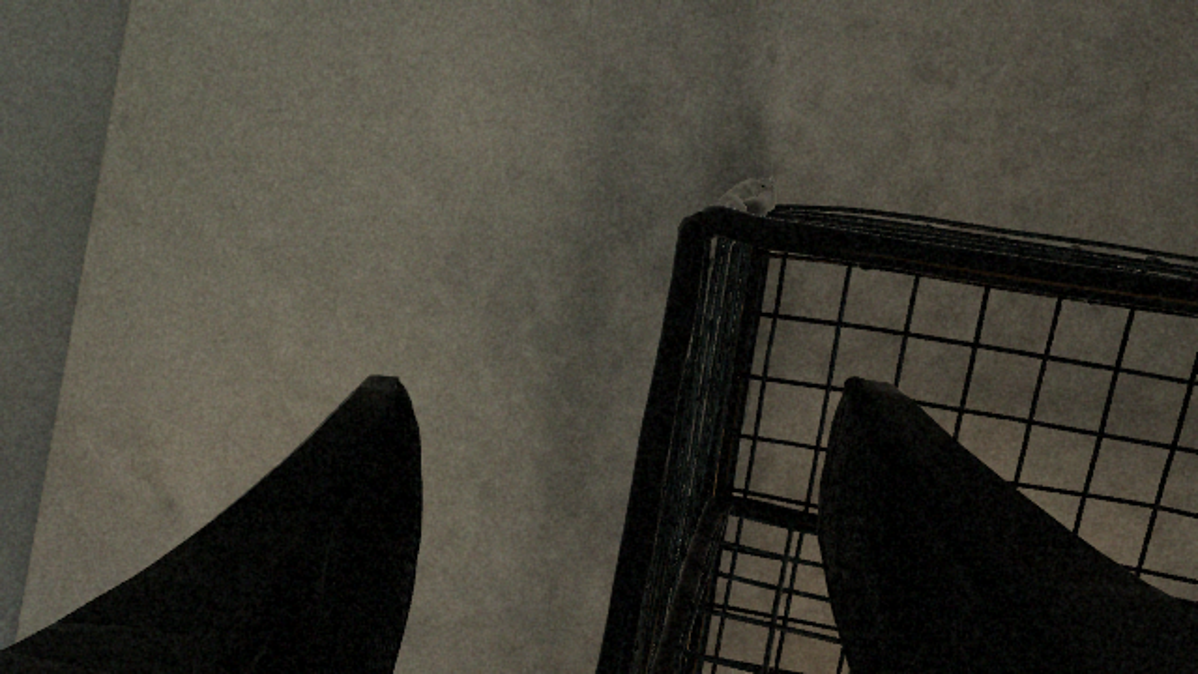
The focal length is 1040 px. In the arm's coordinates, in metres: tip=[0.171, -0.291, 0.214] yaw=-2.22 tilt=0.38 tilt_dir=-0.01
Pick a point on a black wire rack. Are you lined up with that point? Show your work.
Black wire rack: pixel (740, 225)
Going straight down, the gripper lands at: (734, 280)
Offset right in the picture ≈ 0.012 m
Offset up in the picture ≈ 0.025 m
Picture right, in the arm's axes = (cos(yaw), sin(yaw)) = (cos(-2.22), sin(-2.22)) = (-0.605, -0.797)
Picture up, in the arm's axes = (-sin(yaw), cos(yaw)) = (0.797, -0.605)
Move = offset right × picture right + offset up × picture up = 0.012 × (-0.605, -0.797) + 0.025 × (0.797, -0.605) = (0.013, -0.025) m
Goal = tip + move = (0.171, -0.291) + (0.013, -0.025) = (0.184, -0.316) m
Distance to move = √(0.013² + (-0.025)²) = 0.028 m
Lined up (within 0.02 m)? 0.028 ≥ 0.02, so no
